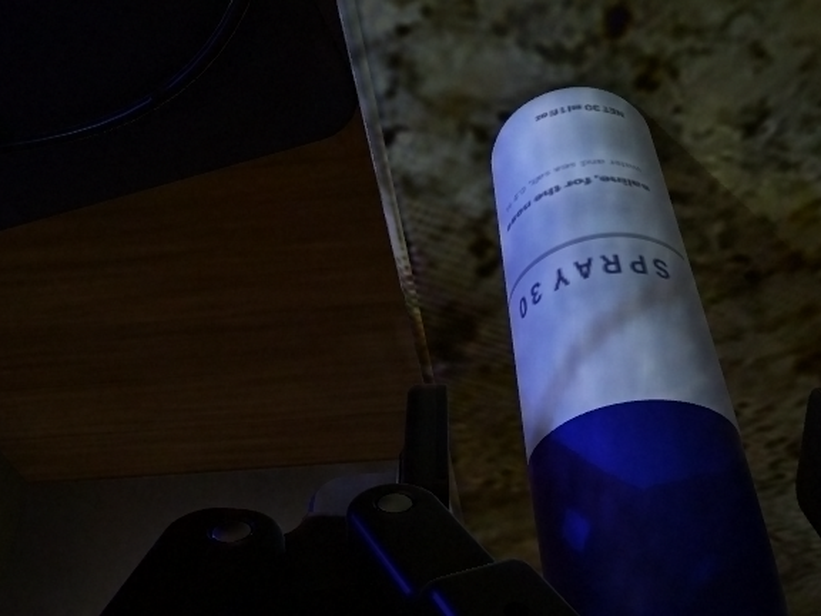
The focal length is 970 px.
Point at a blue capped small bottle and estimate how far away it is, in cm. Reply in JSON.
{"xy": [582, 334], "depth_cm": 16.1}
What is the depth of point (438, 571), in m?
0.103
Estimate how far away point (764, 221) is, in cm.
23.7
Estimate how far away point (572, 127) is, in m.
0.195
